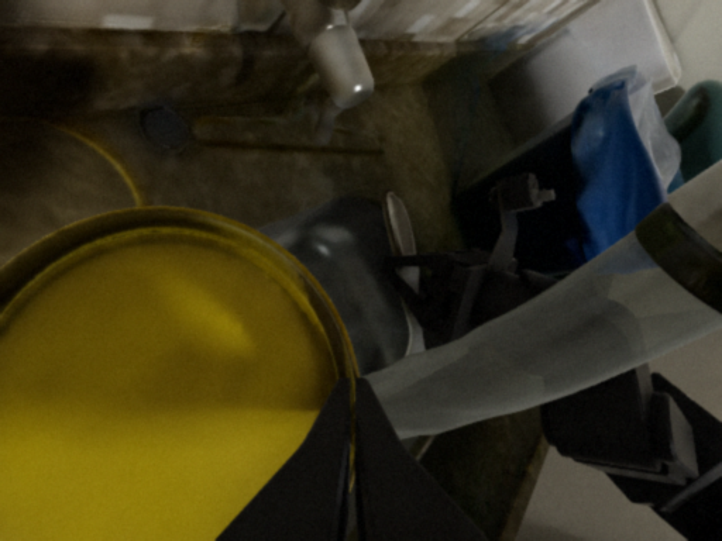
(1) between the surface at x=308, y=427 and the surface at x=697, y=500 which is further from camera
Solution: the surface at x=697, y=500
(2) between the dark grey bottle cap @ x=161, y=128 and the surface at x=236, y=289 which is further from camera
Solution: the dark grey bottle cap @ x=161, y=128
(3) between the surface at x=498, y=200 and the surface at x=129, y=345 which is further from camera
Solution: the surface at x=498, y=200
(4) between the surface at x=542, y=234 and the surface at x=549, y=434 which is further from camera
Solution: the surface at x=542, y=234
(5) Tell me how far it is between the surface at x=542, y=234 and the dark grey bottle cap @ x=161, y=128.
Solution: I'd say 417 millimetres.
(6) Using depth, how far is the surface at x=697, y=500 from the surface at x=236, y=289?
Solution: That's roughly 531 millimetres.
